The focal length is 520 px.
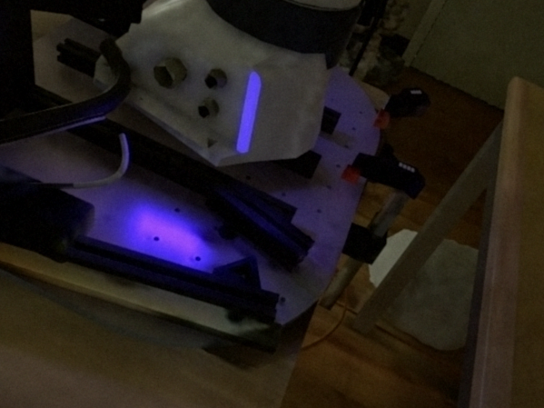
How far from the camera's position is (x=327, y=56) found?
42.2 centimetres

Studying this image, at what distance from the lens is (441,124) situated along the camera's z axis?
2.260 metres

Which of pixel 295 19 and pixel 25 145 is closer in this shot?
pixel 295 19

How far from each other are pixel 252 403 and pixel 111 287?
134mm

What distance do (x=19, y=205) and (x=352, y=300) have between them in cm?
121.6

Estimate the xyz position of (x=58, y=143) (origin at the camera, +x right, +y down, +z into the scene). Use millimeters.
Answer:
(-197, -56, 470)

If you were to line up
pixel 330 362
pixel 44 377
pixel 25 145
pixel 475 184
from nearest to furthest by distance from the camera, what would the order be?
pixel 44 377 < pixel 25 145 < pixel 475 184 < pixel 330 362

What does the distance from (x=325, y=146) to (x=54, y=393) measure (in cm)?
36.9

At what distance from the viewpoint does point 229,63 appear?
1.354ft

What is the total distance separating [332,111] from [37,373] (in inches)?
15.69

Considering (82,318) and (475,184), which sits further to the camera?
(475,184)

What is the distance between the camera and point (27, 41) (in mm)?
447

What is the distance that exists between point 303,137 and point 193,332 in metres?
0.202

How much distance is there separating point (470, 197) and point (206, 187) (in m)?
0.753

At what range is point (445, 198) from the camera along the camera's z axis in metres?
1.118

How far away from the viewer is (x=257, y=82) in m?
0.407

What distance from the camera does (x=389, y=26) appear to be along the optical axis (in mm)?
2167

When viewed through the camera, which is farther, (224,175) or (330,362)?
(330,362)

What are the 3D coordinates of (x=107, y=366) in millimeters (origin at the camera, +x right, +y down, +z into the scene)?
(-115, 114, 357)

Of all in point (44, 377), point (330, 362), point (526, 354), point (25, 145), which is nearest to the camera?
point (44, 377)

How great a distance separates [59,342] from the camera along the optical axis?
1.174ft

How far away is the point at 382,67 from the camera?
7.434 feet

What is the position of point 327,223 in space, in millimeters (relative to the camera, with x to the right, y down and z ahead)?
(53, 18, 500)
